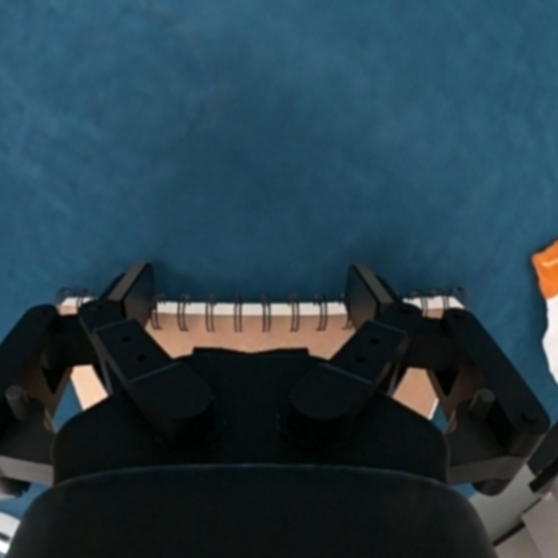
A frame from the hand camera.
[request] Say whether pixel (14, 361) is located less than 2 inches from the camera that shot this.
(A) Yes
(B) No
[reply] (B)
[request] Please give distance of pixel (164, 302) from pixel (405, 307).
(A) 7.2 inches
(B) 12.9 inches
(C) 23.0 inches
(D) 4.1 inches
[reply] (D)
[request] What's the distance to pixel (78, 445) from the camera position?
(A) 4.4 inches
(B) 1.1 inches
(C) 2.2 inches
[reply] (C)
[request] Pixel (162, 371) or pixel (68, 350): which one is nearer the camera?
(A) pixel (162, 371)
(B) pixel (68, 350)
[reply] (A)
[request] Find the distance between pixel (14, 361) and pixel (68, 350).
[reply] 1.0 inches
[request] Looking at this photo, is pixel (164, 302) farther from the camera than pixel (509, 387)?
(A) No
(B) Yes
[reply] (B)
